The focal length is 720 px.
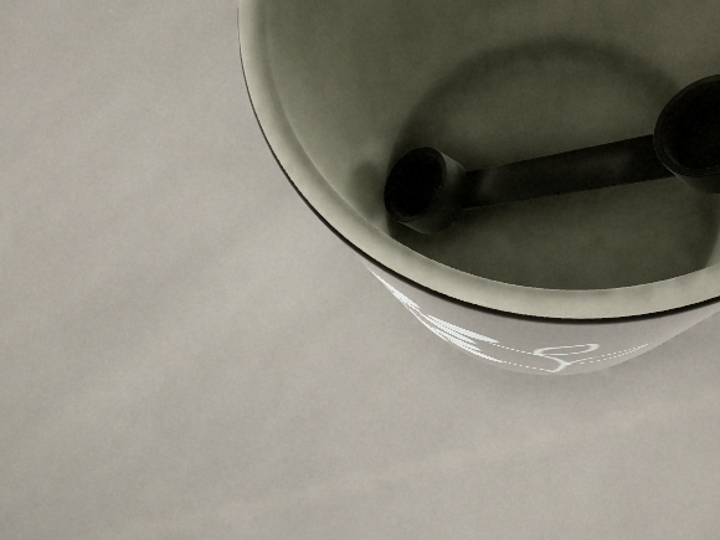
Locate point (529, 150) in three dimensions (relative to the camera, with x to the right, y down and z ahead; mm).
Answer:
(41, -29, 173)

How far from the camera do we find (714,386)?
0.161m

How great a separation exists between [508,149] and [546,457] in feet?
0.240

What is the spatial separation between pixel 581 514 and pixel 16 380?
5.97 inches

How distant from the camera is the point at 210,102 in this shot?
0.671 ft

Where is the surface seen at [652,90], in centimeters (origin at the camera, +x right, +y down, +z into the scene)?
(6.8, -4.2, 16.9)

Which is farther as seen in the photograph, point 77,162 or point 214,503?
point 77,162

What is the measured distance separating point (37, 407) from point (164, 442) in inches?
1.54

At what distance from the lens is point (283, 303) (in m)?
0.188

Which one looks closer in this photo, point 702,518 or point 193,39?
point 702,518

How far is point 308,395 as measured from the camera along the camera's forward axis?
181 mm

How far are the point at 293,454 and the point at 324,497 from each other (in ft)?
0.042

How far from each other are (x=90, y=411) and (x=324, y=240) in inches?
3.06

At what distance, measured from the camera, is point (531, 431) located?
16.8 centimetres

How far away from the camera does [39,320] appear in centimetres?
20.3

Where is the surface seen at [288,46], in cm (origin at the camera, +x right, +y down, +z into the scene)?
(-1.0, -3.1, 10.1)

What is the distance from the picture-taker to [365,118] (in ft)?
0.491

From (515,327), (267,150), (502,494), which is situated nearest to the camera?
(515,327)

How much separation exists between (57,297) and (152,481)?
58 millimetres

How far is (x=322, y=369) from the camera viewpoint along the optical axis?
7.16 inches

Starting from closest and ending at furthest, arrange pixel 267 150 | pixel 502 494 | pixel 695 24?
1. pixel 695 24
2. pixel 502 494
3. pixel 267 150

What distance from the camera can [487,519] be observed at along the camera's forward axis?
166 millimetres

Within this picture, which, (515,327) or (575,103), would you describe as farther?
(575,103)
